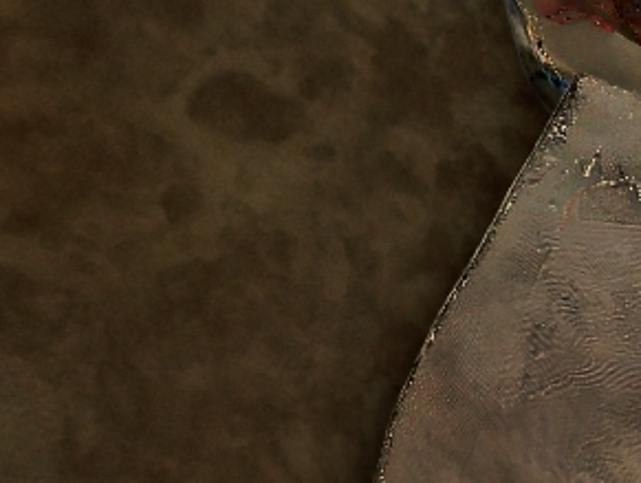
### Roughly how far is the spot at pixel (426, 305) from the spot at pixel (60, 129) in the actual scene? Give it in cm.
roughly 14.7 cm

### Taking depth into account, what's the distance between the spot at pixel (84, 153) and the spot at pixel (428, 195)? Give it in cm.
roughly 13.3 cm

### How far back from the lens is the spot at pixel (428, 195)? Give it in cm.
roughly 42.0 cm

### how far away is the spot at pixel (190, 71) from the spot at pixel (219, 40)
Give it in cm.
roughly 1.8 cm

